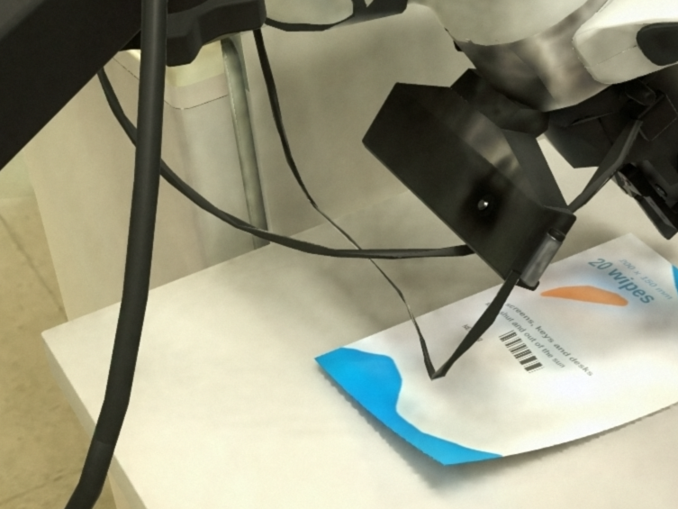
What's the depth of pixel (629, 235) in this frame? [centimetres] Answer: 86.6 cm
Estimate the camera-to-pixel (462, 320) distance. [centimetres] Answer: 81.6 cm
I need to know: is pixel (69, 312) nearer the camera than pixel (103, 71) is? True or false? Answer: False
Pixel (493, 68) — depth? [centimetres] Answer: 65.6 cm
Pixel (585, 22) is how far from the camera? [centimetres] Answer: 63.0 cm
